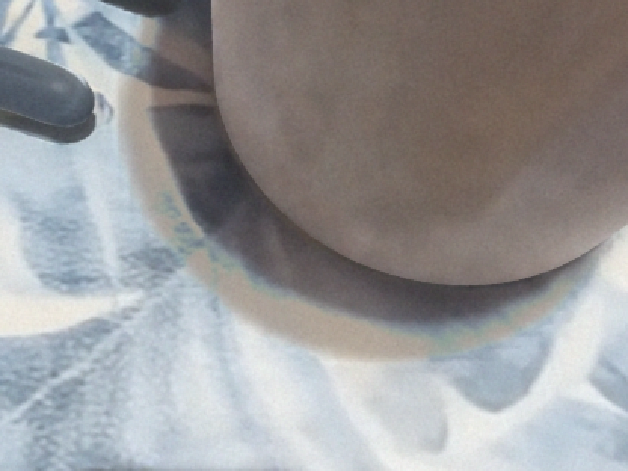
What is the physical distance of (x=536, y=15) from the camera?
66 millimetres

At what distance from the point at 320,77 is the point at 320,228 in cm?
4.5

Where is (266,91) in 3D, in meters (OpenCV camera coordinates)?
(-0.008, -0.023, 0.109)

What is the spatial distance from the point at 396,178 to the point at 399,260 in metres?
0.030

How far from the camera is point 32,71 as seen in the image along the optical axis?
0.131 meters

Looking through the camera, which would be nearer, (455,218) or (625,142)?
(625,142)

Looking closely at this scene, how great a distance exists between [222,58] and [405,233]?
0.046 metres

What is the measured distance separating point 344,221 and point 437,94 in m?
0.045

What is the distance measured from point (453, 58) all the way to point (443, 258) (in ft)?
0.181

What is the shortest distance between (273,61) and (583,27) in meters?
0.046

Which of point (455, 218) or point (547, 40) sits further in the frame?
point (455, 218)

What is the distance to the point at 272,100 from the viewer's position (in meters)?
0.109

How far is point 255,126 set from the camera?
0.401 feet

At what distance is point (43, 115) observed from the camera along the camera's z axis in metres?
0.134

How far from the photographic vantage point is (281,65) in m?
0.099

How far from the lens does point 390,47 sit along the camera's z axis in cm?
7.9

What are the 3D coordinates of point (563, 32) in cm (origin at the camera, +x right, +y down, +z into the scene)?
(2.3, -1.9, 6.7)

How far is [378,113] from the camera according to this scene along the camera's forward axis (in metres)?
0.091

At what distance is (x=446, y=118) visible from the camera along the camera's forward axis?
0.085 m

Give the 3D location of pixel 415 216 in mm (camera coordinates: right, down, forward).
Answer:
(16, -3, 111)
